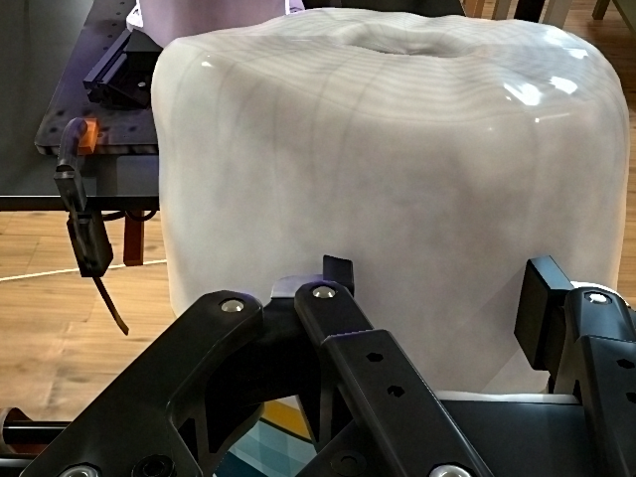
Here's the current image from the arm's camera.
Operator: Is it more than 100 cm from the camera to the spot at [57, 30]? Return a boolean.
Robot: False
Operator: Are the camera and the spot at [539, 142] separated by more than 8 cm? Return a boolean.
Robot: True
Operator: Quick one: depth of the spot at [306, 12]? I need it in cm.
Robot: 23.1
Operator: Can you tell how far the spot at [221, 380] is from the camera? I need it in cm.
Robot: 12.1
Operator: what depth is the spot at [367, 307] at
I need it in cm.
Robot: 14.8
